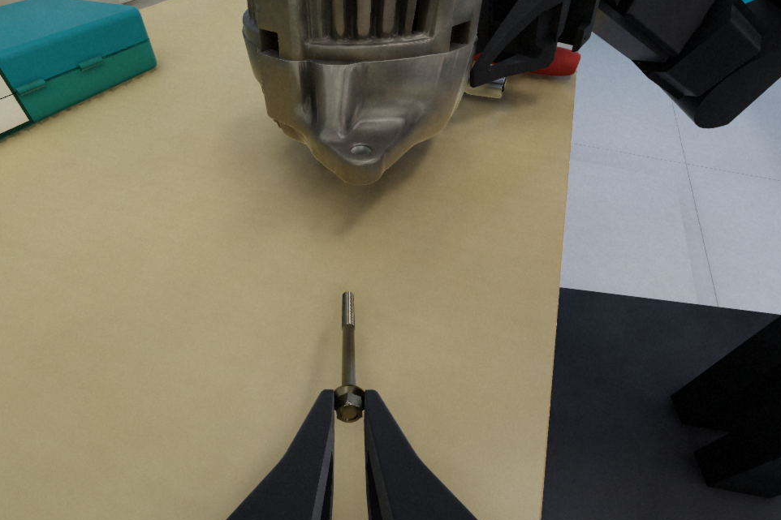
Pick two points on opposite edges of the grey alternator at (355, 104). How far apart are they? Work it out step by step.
True size ≈ 10.9 cm
Edge pixels: (265, 105), (458, 104)
Size in pixels = sqrt((458 - 265)^2 + (105 - 104)^2) = 193 px
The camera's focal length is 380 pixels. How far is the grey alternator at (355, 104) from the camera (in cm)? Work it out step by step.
Distance = focal length * true size / size in pixels = 380 * 10.9 / 193 = 21.5 cm
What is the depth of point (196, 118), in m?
0.336
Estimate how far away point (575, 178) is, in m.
1.527
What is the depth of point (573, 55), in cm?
35.4
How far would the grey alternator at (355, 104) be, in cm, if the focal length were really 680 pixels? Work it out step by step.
Distance = focal length * true size / size in pixels = 680 * 10.9 / 193 = 38.4 cm
